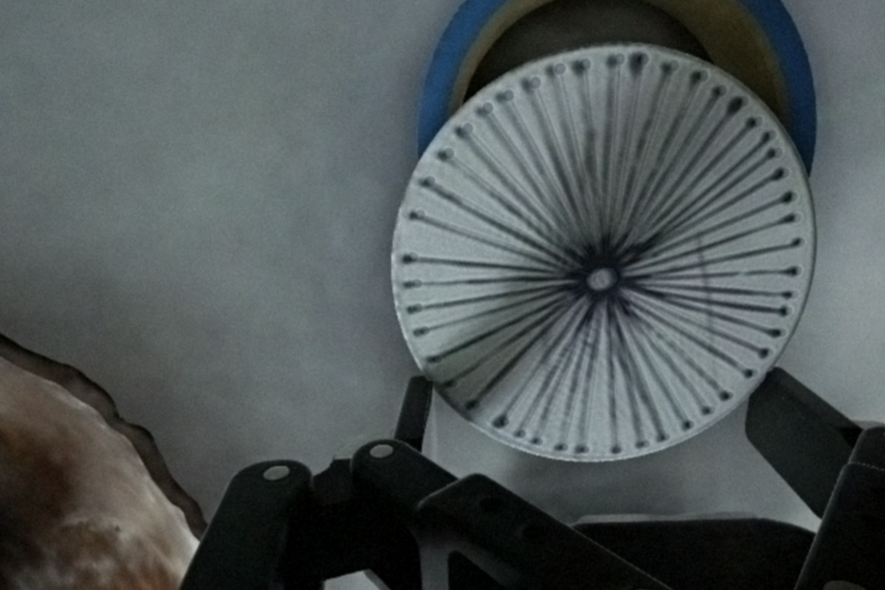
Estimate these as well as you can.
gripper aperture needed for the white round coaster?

10.1 cm

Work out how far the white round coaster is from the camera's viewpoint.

14.2 cm

